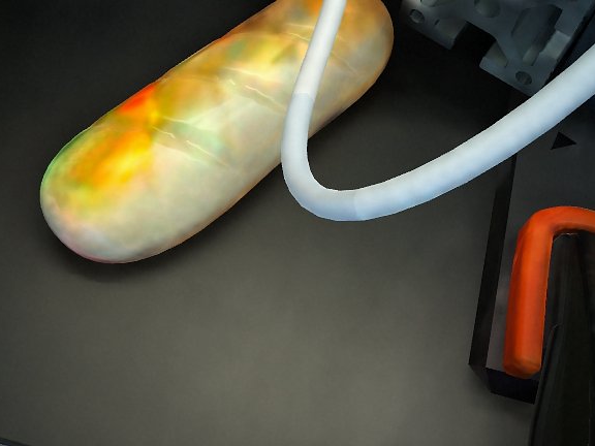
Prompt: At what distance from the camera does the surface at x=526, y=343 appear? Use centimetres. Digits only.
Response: 17.2

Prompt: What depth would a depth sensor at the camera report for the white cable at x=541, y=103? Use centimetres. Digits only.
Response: 8.3

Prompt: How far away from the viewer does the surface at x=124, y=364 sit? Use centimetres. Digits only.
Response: 18.5

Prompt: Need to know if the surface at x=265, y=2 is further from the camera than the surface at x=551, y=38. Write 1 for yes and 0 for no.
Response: 1

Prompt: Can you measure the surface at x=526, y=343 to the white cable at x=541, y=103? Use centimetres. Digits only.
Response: 9.9

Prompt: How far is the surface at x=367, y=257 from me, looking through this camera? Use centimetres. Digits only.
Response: 20.1

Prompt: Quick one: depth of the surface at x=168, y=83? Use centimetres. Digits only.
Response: 19.2

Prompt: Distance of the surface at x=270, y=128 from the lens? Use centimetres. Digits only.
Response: 19.3

